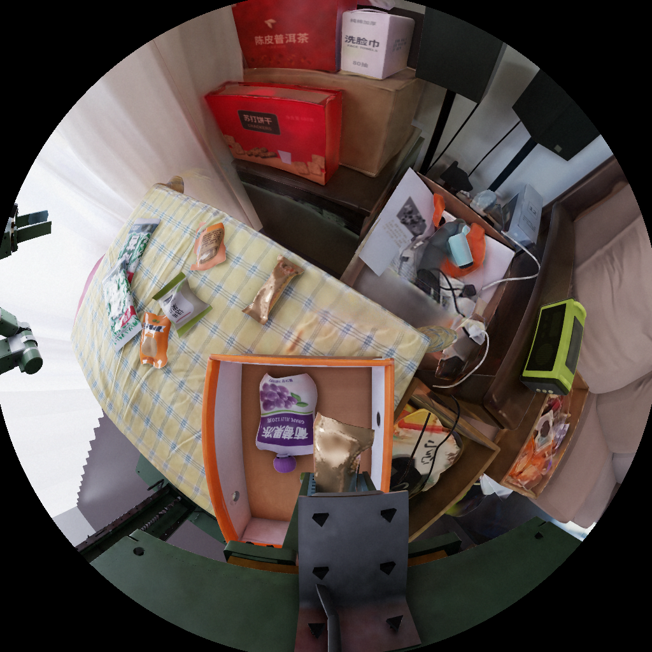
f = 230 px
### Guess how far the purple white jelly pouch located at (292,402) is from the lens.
Close to 9.8 inches.

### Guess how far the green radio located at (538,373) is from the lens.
Close to 9.6 inches.

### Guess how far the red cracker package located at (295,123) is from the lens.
Close to 13.4 inches.

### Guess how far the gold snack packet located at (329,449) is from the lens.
Close to 4.6 inches.

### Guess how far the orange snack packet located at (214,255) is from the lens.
Close to 11.3 inches.

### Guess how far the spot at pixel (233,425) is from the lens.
Close to 9.7 inches.

